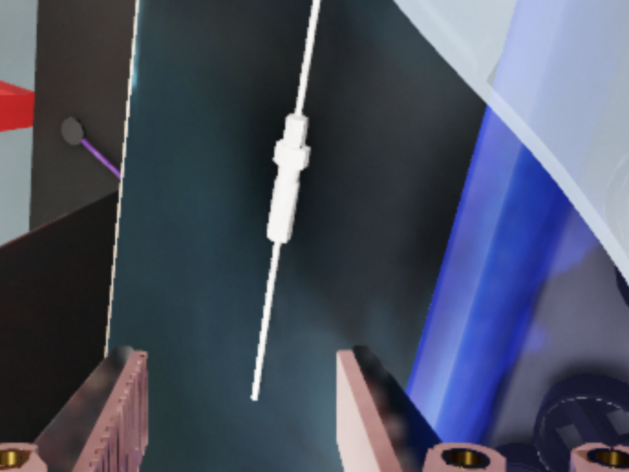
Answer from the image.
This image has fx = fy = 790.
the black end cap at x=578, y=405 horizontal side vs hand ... right
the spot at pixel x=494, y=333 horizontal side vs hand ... right
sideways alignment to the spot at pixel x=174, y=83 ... left 1.9cm
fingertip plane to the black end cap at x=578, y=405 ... 0.7cm
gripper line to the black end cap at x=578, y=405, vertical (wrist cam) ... down 0.5cm
